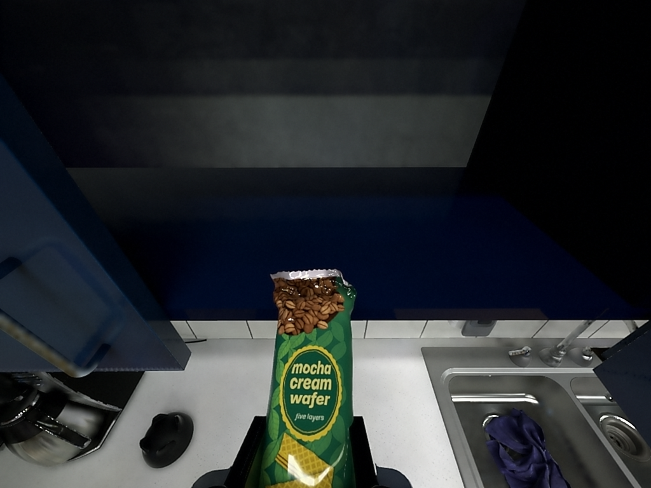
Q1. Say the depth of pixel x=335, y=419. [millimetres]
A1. 106 millimetres

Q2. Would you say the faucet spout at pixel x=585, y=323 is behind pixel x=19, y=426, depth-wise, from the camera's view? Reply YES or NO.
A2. YES

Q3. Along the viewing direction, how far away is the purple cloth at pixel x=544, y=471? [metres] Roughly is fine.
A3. 0.66 metres

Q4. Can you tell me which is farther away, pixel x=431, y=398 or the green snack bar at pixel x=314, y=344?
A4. pixel x=431, y=398

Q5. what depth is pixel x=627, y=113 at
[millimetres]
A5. 222 millimetres

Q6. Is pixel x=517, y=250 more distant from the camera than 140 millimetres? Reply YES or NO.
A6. YES

